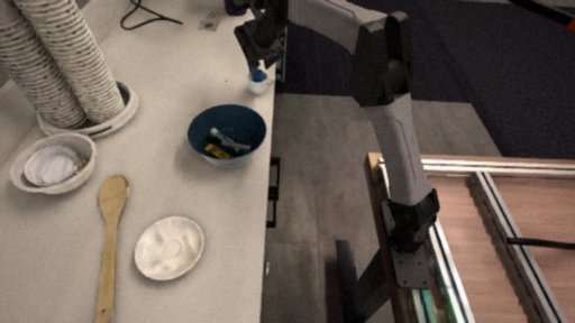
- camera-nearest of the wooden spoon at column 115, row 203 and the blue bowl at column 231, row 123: wooden spoon
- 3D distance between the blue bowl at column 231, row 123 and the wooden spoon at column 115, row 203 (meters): 0.32
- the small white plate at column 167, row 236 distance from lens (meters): 0.57
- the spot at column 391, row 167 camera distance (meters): 0.55
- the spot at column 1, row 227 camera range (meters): 0.57
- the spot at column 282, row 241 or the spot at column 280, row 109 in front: spot at column 282, row 241
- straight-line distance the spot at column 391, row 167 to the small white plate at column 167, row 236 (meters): 0.44
